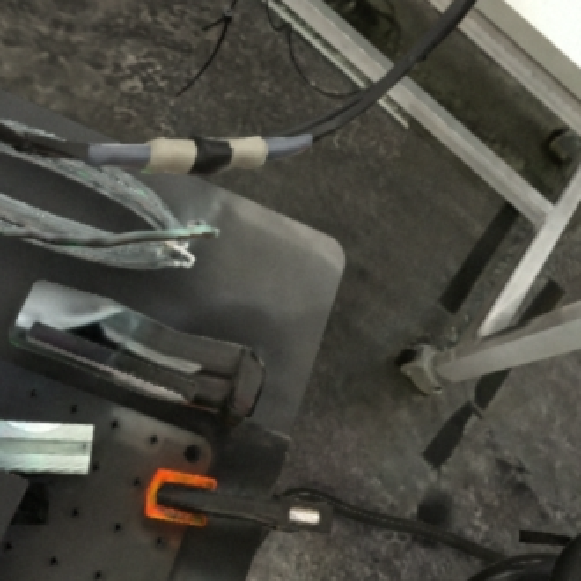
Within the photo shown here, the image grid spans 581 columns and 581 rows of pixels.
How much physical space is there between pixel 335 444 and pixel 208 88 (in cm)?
85.1

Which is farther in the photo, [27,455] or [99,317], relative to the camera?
[99,317]

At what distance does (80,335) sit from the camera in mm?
337

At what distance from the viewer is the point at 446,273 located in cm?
139.2

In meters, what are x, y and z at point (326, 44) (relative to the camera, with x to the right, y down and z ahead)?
(0.095, -0.648, 1.506)

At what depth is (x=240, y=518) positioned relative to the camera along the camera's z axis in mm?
348

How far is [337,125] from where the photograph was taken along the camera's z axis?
24.2 centimetres

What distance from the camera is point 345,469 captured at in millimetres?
1169

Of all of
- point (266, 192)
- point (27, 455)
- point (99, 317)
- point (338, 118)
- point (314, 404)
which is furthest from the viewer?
point (266, 192)

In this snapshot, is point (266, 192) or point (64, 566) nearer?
point (64, 566)

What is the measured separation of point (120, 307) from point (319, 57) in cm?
130.3

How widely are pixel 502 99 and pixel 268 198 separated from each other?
813 mm

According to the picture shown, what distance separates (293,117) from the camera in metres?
1.40

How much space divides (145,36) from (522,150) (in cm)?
104.1

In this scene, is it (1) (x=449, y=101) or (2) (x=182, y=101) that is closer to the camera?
(2) (x=182, y=101)

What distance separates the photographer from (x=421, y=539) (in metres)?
1.17

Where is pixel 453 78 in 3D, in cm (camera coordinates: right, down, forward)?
(45.9, -59.8, 161.1)

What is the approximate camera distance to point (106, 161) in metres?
0.19

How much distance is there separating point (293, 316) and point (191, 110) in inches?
40.29

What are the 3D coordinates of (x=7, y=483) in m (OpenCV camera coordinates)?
(-0.140, 0.095, 0.292)

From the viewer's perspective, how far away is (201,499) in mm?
332

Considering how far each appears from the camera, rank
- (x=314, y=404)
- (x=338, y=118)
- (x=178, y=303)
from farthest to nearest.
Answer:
1. (x=314, y=404)
2. (x=178, y=303)
3. (x=338, y=118)

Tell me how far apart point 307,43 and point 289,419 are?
1.31 meters
